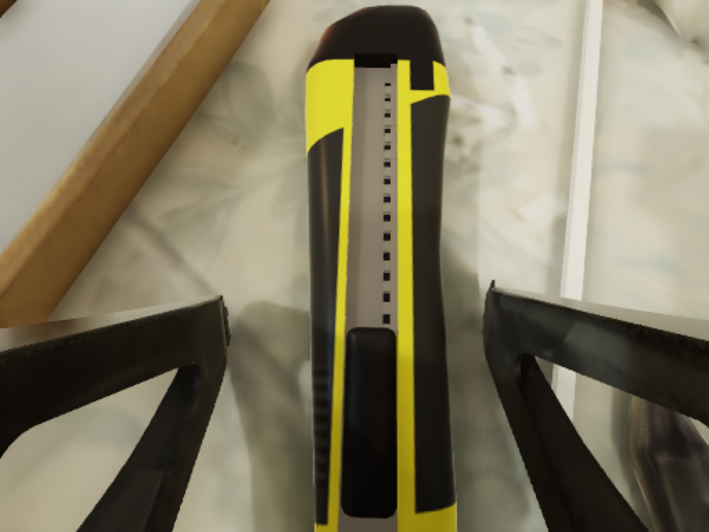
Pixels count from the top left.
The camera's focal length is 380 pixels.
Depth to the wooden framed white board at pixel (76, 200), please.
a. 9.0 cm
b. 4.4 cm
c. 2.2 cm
a.
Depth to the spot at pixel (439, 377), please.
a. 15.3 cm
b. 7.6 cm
b.
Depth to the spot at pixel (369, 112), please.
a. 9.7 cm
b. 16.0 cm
a.
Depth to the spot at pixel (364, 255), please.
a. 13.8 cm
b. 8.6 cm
b.
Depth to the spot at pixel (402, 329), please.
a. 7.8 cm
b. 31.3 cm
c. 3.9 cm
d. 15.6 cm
a.
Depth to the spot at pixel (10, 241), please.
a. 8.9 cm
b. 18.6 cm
a.
